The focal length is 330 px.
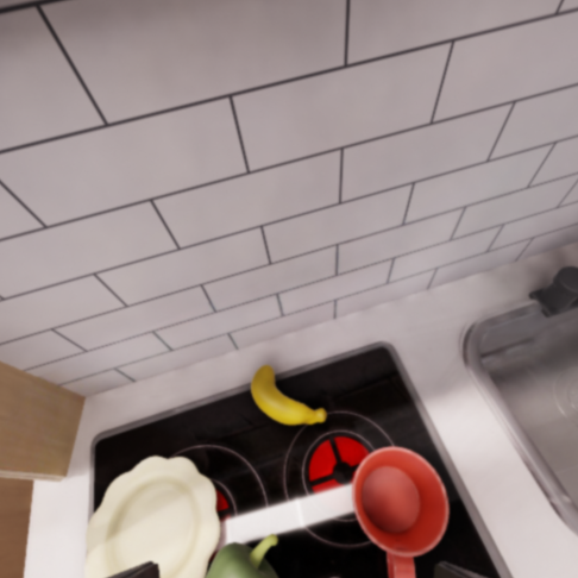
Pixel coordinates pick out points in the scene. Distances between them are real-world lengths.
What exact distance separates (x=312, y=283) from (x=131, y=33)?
0.608 ft

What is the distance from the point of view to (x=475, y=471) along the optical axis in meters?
0.245

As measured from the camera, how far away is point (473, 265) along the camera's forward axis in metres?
0.322

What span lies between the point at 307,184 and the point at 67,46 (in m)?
0.112

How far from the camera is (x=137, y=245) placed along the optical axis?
0.605 ft

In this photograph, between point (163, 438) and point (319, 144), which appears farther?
point (163, 438)

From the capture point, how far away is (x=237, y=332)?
0.293 meters

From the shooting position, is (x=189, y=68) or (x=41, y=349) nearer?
(x=189, y=68)

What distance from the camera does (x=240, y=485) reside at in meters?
0.252

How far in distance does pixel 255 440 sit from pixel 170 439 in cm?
7.1

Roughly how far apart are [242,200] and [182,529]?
0.772ft

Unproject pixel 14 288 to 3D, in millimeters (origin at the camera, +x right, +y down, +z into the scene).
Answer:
(-148, 0, 184)

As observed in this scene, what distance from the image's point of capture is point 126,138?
139 mm

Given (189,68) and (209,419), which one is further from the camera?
(209,419)

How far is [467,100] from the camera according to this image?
0.170 meters

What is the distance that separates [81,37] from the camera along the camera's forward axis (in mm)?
110

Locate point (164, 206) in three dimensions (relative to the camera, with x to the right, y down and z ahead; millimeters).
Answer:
(-62, -41, 169)

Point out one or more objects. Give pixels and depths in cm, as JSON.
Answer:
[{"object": "red cup", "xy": [404, 525], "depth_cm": 22.7}, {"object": "yellow banana", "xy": [277, 403], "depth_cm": 26.2}]
